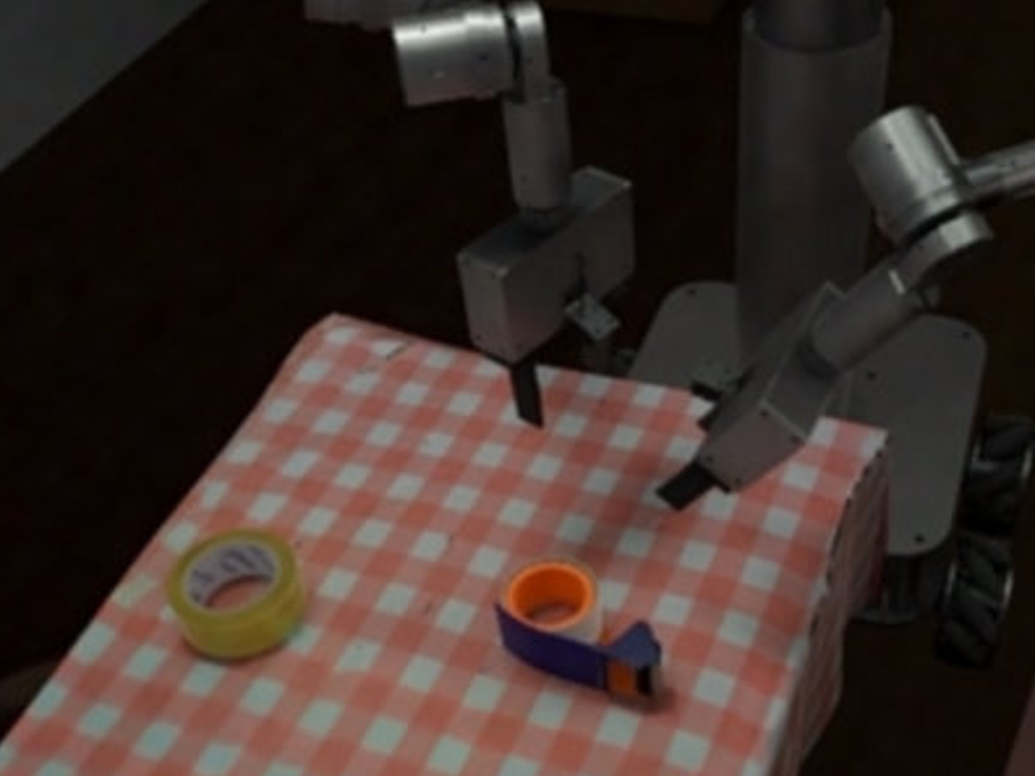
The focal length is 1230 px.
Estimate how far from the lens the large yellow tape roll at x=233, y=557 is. ~42.9 in
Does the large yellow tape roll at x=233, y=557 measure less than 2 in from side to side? no
